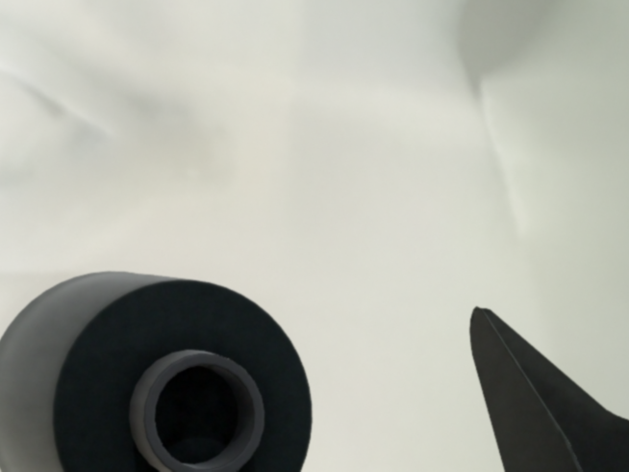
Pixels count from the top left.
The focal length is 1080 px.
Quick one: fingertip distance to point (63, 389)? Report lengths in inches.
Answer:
Looks like 2.1 in.
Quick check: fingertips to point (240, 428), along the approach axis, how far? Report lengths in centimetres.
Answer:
I'd say 2.5 cm.
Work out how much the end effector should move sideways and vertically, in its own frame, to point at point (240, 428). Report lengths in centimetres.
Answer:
Move the gripper 1.6 cm to the right and 4.8 cm down.
